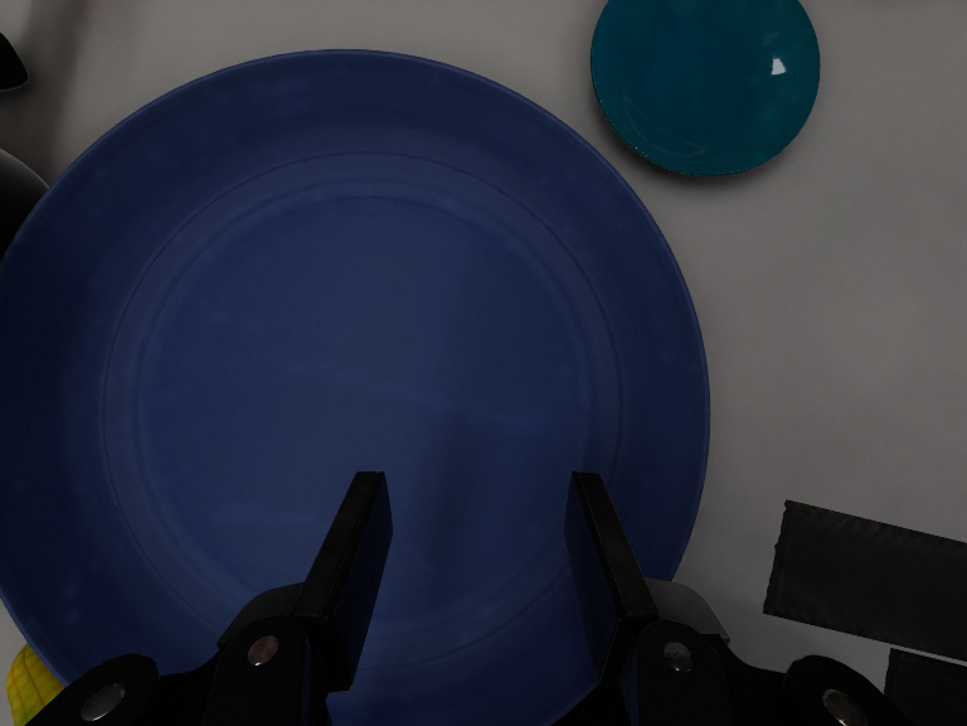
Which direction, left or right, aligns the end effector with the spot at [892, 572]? My answer: right.
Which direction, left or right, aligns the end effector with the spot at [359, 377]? My answer: left.
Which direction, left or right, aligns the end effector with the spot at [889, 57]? My answer: right.
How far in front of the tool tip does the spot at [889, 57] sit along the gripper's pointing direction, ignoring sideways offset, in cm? The spot at [889, 57] is 13.9 cm ahead.
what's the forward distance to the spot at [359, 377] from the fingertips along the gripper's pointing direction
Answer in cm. It's 6.1 cm.
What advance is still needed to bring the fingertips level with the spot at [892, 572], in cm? Approximately 3.7 cm.
